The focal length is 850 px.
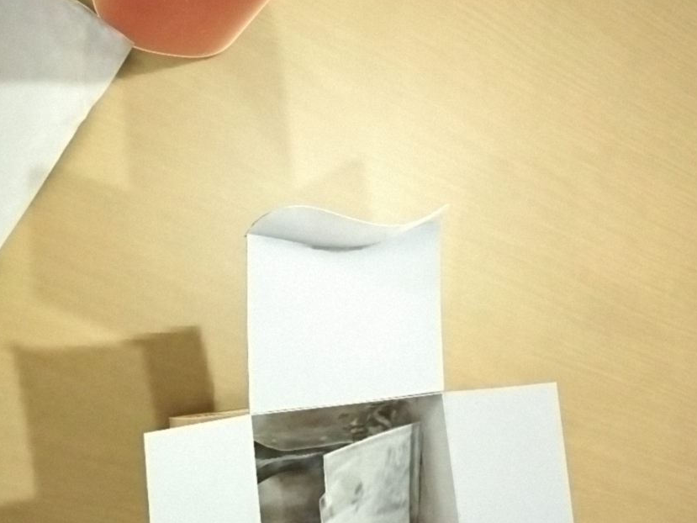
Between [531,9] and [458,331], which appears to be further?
[531,9]

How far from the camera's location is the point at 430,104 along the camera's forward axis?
18.81 inches

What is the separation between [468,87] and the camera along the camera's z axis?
0.49 meters

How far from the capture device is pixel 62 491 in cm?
36.0

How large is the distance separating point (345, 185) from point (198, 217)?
0.08 meters

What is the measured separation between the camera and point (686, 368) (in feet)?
1.75

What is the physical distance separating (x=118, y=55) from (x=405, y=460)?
0.23 m

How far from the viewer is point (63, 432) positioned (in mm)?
364

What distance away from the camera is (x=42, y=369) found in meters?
0.36

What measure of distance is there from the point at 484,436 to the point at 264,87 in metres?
0.21

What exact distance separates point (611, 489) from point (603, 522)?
0.063 feet

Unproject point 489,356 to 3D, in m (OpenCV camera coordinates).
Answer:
(0.077, 0.052, 0.470)

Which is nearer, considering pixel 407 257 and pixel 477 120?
pixel 407 257

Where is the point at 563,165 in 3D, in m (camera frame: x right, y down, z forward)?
(0.129, -0.058, 0.515)

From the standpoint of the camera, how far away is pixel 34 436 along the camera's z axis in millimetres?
359

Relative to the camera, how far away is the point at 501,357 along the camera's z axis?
1.553 ft

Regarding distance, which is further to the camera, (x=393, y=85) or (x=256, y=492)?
(x=393, y=85)
